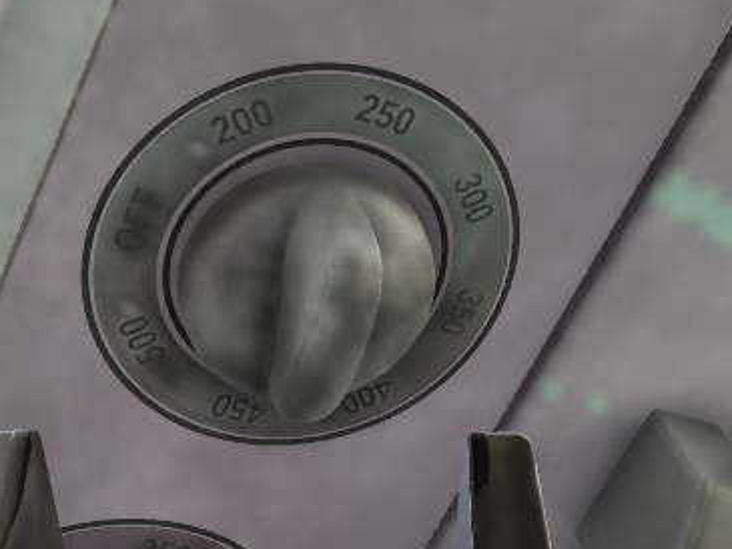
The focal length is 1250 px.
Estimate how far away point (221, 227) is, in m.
0.15
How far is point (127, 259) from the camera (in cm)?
16.0
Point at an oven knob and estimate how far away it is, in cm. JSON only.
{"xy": [305, 237], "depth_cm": 15.0}
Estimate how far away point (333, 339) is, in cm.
14.7
